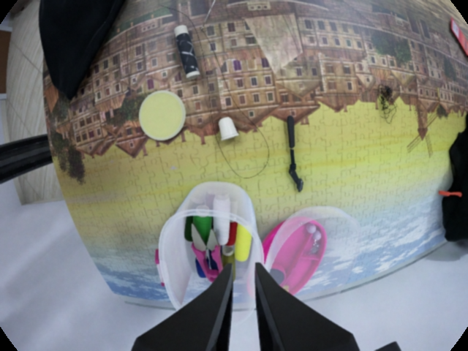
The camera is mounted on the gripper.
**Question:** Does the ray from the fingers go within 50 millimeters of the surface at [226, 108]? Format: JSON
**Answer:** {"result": false}

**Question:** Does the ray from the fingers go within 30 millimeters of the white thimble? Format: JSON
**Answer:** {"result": false}

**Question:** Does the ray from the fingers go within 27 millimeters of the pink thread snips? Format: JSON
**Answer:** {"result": false}

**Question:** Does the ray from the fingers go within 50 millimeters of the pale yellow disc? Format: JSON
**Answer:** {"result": false}

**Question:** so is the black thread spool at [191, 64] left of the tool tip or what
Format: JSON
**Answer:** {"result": true}

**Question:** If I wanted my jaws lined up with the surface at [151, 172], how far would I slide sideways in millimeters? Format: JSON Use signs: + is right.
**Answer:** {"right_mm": -93}

